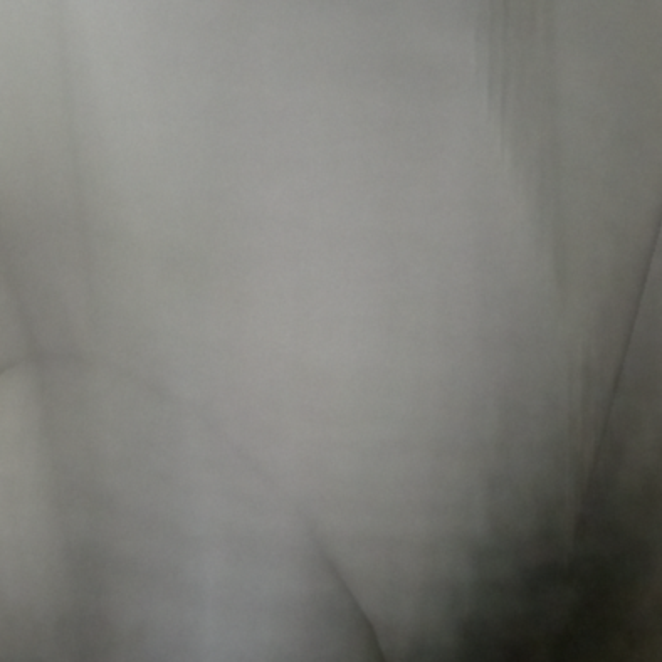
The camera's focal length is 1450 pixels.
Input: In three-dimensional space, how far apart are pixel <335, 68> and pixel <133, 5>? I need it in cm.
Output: 0.9
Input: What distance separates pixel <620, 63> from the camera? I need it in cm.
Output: 6.7
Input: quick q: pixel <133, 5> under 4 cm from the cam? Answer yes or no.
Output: no
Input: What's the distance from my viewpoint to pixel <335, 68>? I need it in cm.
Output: 6.2
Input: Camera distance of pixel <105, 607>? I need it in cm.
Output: 8.1
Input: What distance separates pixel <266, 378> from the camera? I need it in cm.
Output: 7.2
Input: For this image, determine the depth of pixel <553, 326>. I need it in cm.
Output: 6.9
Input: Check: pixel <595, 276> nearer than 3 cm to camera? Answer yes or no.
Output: no
